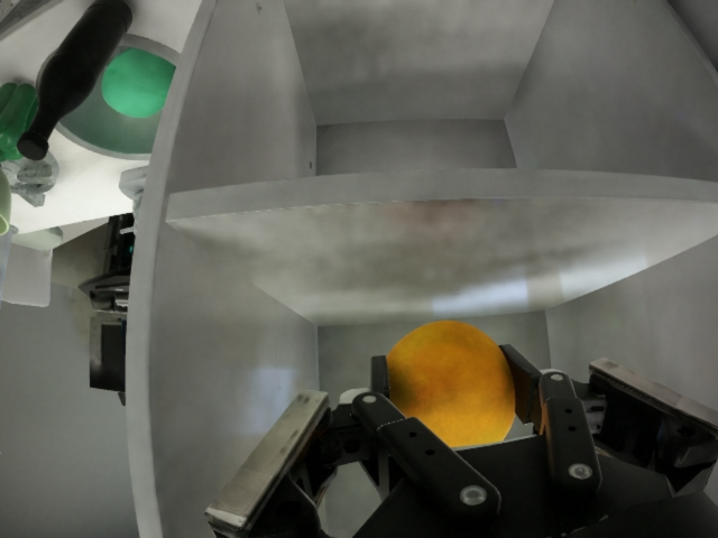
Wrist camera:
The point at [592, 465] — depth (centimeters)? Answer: Approximately 6.3 centimeters.
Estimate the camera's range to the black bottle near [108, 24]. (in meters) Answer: It's about 0.136 meters away.
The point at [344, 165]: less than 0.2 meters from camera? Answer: No
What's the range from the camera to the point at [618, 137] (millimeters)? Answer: 201 millimeters.
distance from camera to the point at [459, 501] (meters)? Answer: About 0.062 meters.
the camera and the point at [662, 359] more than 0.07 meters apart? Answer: Yes
